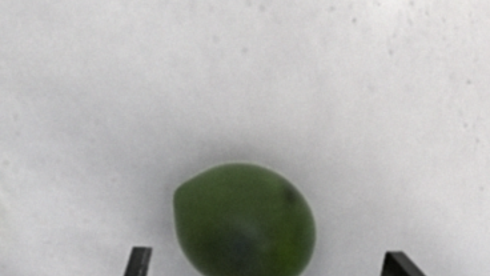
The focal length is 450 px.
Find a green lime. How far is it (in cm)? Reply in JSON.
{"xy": [246, 230], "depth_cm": 17.1}
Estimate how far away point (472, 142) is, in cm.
21.5
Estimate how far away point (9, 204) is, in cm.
22.7
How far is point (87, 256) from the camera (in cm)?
24.0
